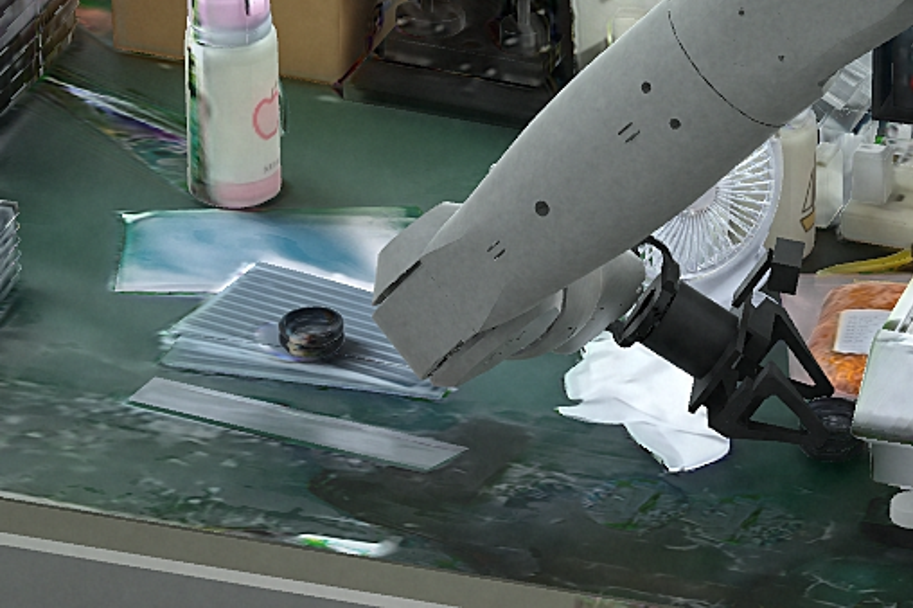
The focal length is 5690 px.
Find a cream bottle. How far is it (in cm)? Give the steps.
Location: (239, 71)
Edge pixels: (185, 76), (278, 76)
Apparent size = 278 - 185 = 93 px
True size ≈ 7.5 cm
Distance = focal length × true size / apparent size = 5690 × 7.5 / 93 = 458.9 cm
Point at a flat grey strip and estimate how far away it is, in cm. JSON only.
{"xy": [306, 429], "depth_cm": 433.9}
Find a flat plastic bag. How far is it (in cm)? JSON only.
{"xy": [184, 250], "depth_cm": 459.9}
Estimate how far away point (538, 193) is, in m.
3.715
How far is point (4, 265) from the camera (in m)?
4.507
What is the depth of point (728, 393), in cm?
429.3
